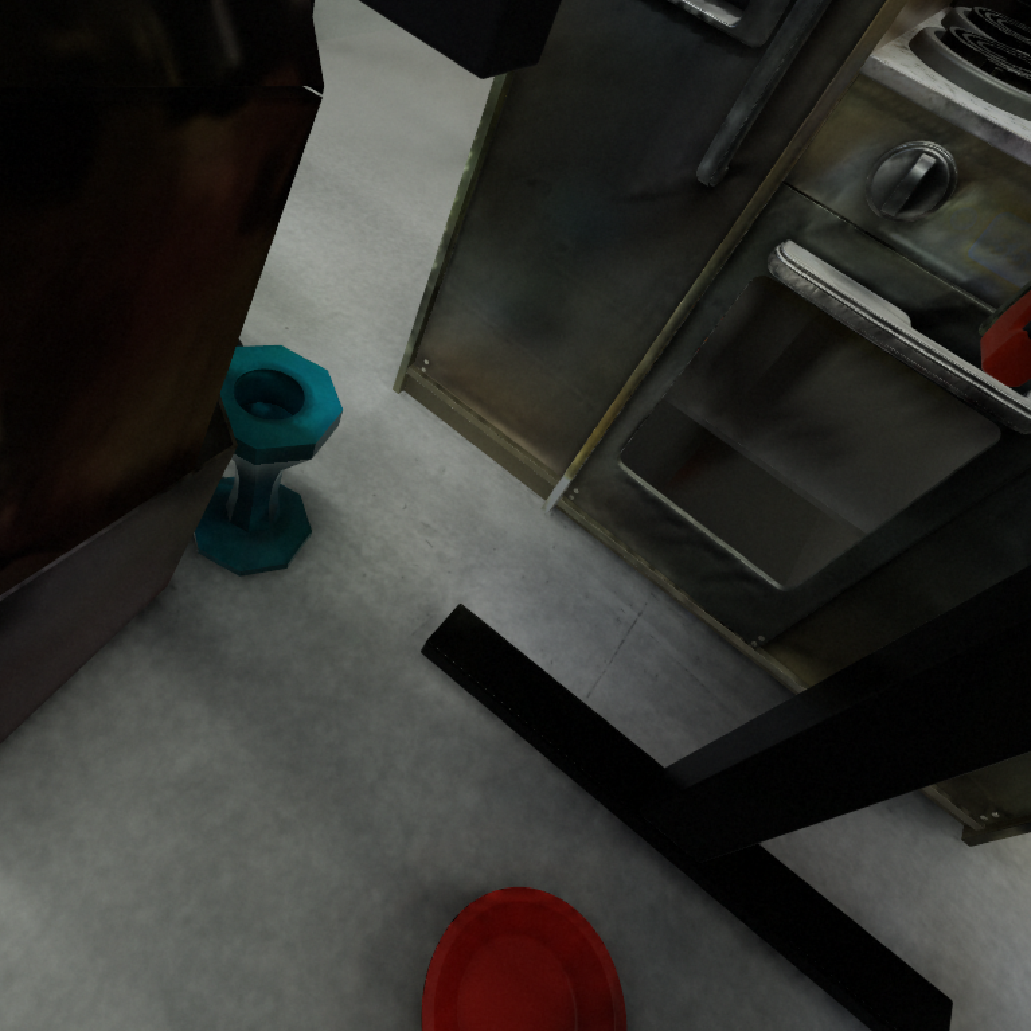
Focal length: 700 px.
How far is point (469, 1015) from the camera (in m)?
0.558
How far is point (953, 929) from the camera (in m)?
0.740
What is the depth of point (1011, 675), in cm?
38.9
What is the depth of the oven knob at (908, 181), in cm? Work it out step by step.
Actual size ≈ 4.9 cm
Edge pixels: (886, 160), (933, 206)
Apparent size = √((933 − 886)² + (206 − 160)²) = 66 px
Distance = focal length × actual size ÷ apparent size = 700 × 4.9 ÷ 66 = 52.0 cm
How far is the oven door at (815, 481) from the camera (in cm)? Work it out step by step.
Actual size ≈ 43.3 cm
Edge pixels: (719, 619), (954, 284)
Apparent size = √((954 − 719)² + (619 − 284)²) = 409 px
Distance = focal length × actual size ÷ apparent size = 700 × 43.3 ÷ 409 = 74.1 cm
